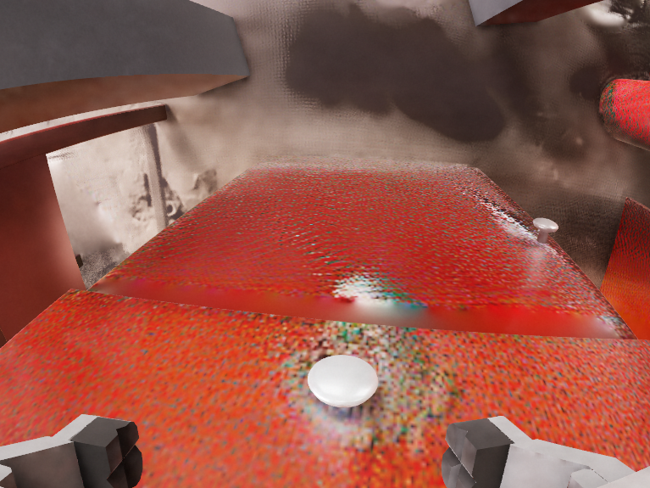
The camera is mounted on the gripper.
[INFO] estimated 3D distance, the red fire extinguisher at pixel column 625, row 114 to the spot at pixel column 74, row 389: 888 mm
[INFO] depth of the red fire extinguisher at pixel column 625, row 114: 565 mm
[INFO] direct distance the spot at pixel column 394, row 411–the spot at pixel column 594, row 176: 856 mm
[INFO] the spot at pixel column 609, row 130 behind the spot at pixel column 74, row 389 (depth): 514 mm
[INFO] direct distance the spot at pixel column 609, row 130–the spot at pixel column 569, row 394: 786 mm
[INFO] the spot at pixel column 569, row 394 depth value: 148 mm
[INFO] point-to-point distance the spot at pixel column 163, row 457–the spot at pixel column 373, row 470: 77 mm
[INFO] the spot at pixel column 163, row 457 observed depth: 117 mm
